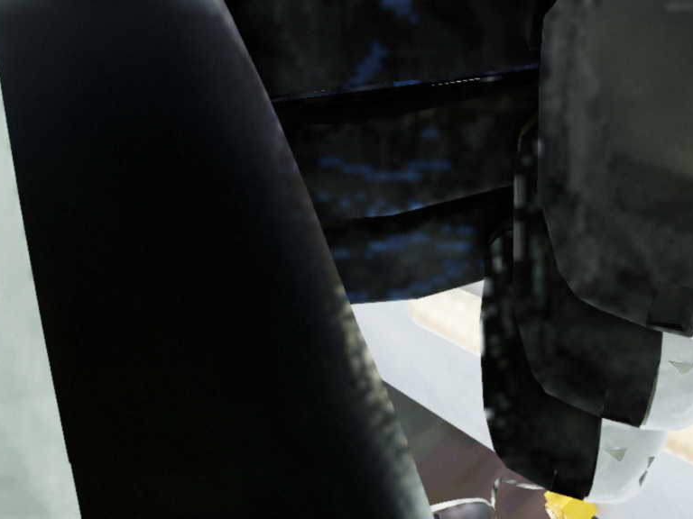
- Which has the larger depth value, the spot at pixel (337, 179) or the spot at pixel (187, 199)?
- It's the spot at pixel (337, 179).
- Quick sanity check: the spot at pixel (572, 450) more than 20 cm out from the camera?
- nope
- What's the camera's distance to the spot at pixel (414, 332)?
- Looks like 73.7 cm.
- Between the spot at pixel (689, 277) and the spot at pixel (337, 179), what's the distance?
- Just about 4.4 cm.
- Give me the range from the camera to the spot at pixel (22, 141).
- It's 6.6 cm away.
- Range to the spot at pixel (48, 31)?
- It's about 7.3 cm away.
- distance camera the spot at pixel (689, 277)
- 7.2 cm from the camera.
